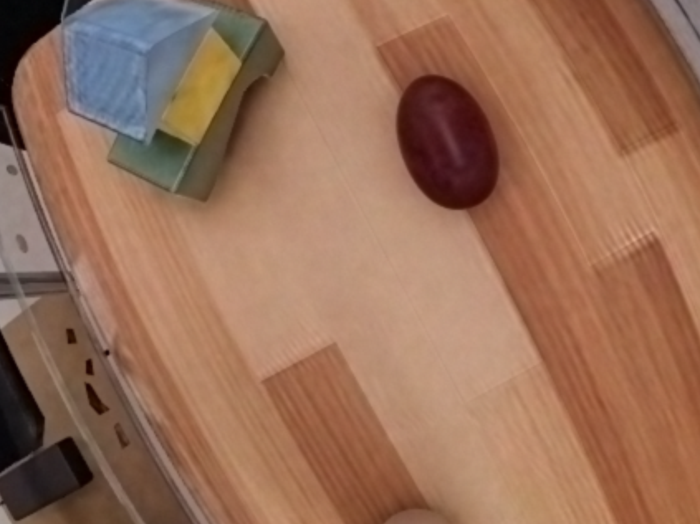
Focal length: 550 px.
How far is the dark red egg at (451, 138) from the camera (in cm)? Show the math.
Physical span ≈ 3.2 cm
Opposite edges: (403, 163), (489, 120)
Apparent span = sqrt((489 - 403)^2 + (163 - 120)^2) = 96 px
Distance = focal length * physical span / apparent span = 550 * 3.2 / 96 = 18.3 cm
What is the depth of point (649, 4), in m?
0.176
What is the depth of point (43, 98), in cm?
17.7
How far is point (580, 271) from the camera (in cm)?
18.4
